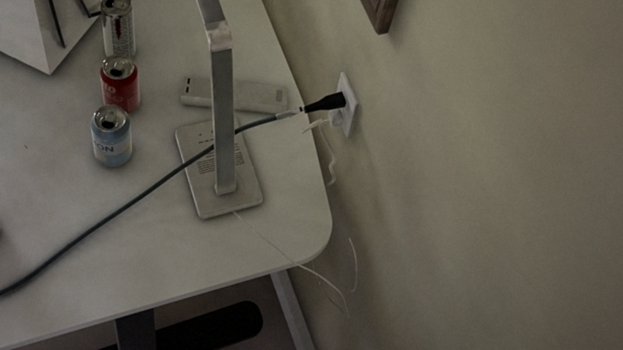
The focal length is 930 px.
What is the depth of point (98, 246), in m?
1.59
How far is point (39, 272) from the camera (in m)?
1.54
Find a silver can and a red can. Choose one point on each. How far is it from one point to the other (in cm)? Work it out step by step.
Silver can: pixel (123, 35), depth ≈ 172.7 cm
Red can: pixel (115, 90), depth ≈ 165.8 cm
Offset across the image ≈ 10.1 cm
Depth offset = 172.7 - 165.8 = 6.9 cm
Straight-line distance = √(offset across the image² + depth offset²) = √(10.1² + 6.9²) = 12.2 cm
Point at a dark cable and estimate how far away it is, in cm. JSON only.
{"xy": [114, 215], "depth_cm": 159.2}
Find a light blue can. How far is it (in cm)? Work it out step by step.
Pixel: (114, 135)
Opposite edges: (92, 136), (131, 134)
Size in pixels = √((131 - 92)² + (136 - 134)²) = 39 px
Real size ≈ 6.6 cm
Depth = focal length · real size / size in pixels = 930 · 6.6 / 39 = 157.4 cm
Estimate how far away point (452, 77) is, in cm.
117.4
